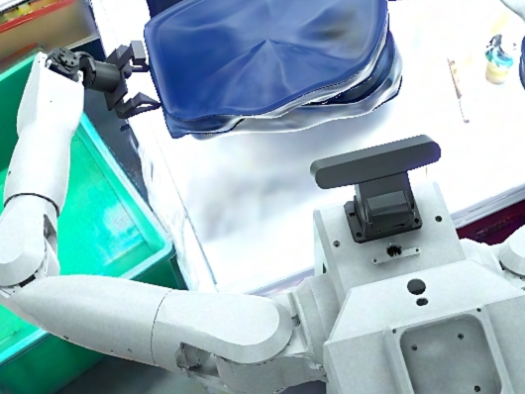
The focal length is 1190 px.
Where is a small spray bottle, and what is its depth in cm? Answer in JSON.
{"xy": [496, 75], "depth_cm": 261.9}
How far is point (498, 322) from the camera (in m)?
1.499
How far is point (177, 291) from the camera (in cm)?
177.0
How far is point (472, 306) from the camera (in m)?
1.463
